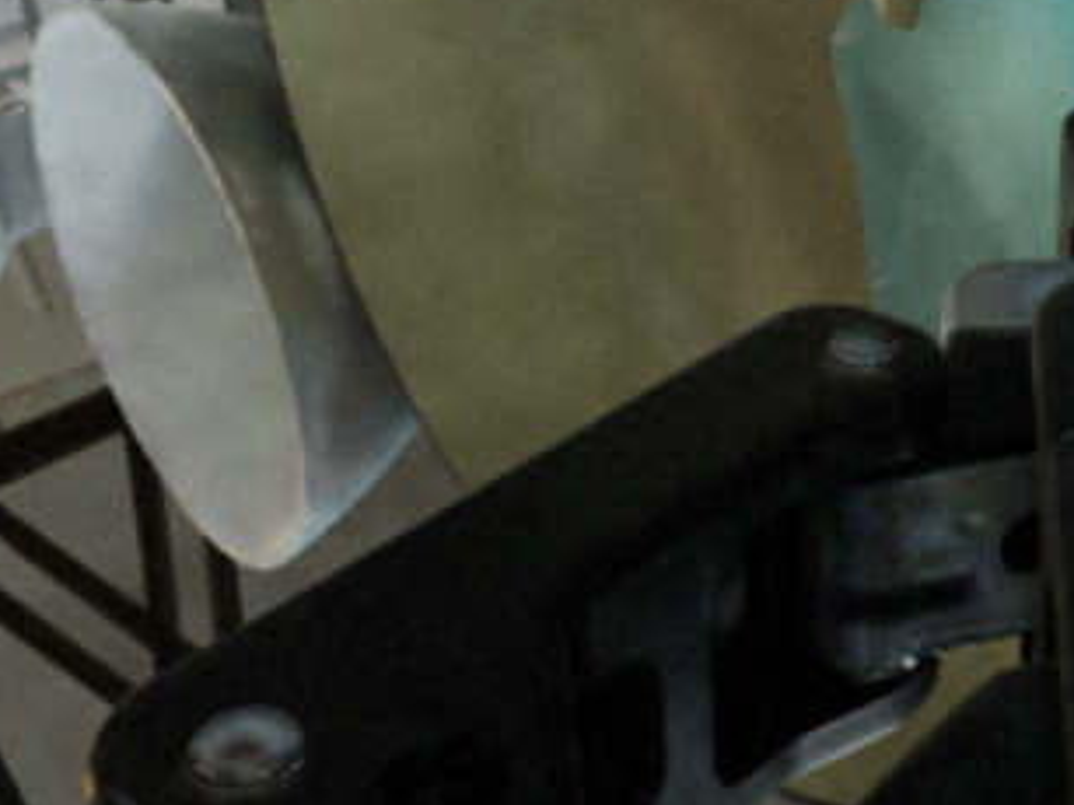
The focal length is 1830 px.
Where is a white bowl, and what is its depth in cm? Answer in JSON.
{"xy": [260, 470], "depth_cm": 52.9}
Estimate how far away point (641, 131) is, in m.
0.44
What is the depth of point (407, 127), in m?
0.44
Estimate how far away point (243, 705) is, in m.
0.09
